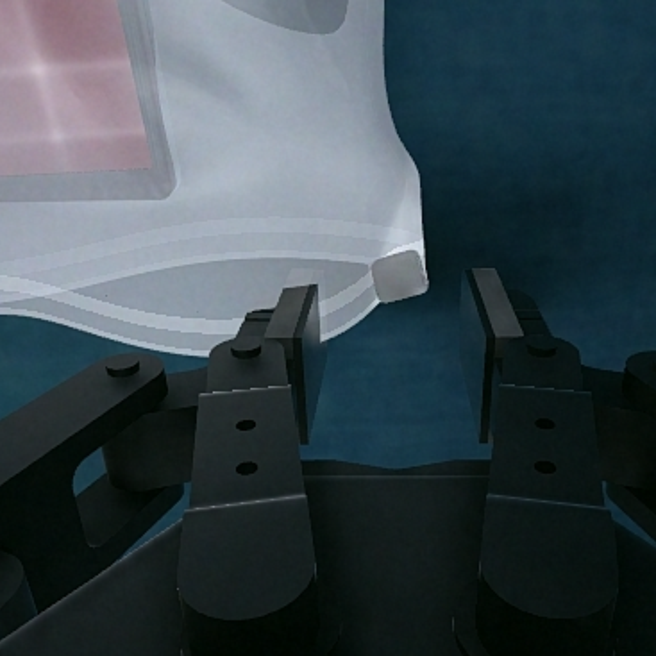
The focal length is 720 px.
To reach the surface at 610,281, the hand has to go right.
To reach the surface at 529,22, the hand has to go right.
The TCP, moving up or down in the tool frame to center on the surface at 529,22, needs to go 5.8 cm up.
The approach depth from the fingertips to the surface at 610,281 is about 2.2 cm.
The approach-axis offset between the TCP and the surface at 529,22 is 2.1 cm.
